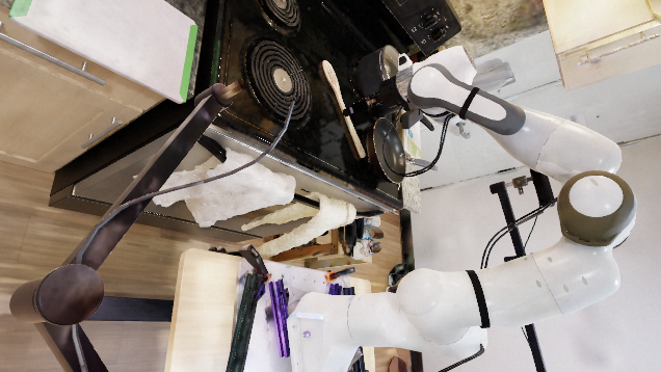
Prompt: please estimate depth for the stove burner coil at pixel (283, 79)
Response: 0.884m.

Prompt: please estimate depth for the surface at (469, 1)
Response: 1.281m.

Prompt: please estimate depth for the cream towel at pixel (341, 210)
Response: 1.074m.

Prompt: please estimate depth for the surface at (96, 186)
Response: 1.026m.

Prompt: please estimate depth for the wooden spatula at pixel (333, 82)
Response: 1.065m.

